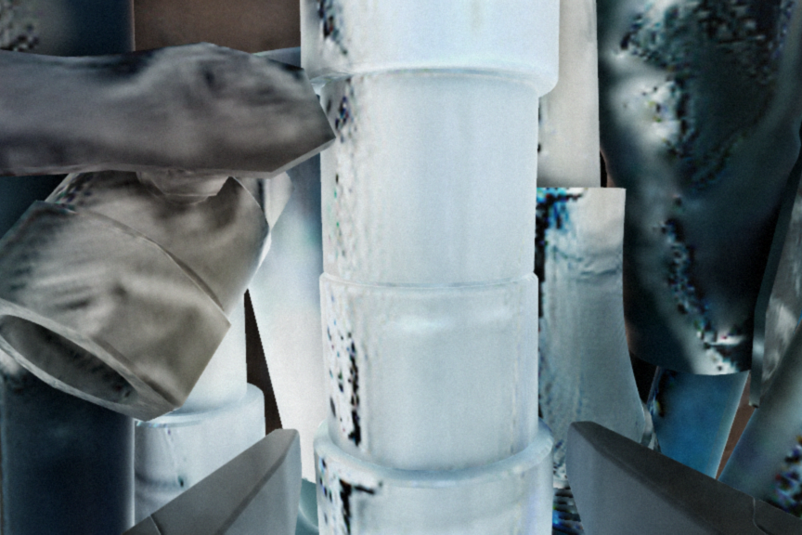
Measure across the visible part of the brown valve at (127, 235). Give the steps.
Real size ~ 5.0 cm
Edges: (127, 416), (128, 52)
Size in pixels = sqrt((128 - 127)**2 + (416 - 52)**2) = 364 px
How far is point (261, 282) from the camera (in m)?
0.114
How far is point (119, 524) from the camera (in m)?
0.102
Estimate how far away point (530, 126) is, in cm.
8.8
